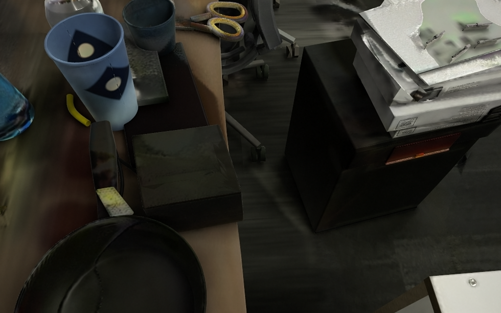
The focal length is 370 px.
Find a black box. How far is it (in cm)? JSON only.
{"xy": [171, 179], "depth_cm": 39.3}
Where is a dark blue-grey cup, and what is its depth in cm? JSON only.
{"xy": [147, 15], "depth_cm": 58.4}
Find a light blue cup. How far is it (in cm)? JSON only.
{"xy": [76, 54], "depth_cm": 46.4}
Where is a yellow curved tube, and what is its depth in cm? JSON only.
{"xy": [69, 104], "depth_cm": 53.0}
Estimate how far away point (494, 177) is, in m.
1.39
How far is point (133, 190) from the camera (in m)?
0.47
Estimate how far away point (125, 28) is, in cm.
59.2
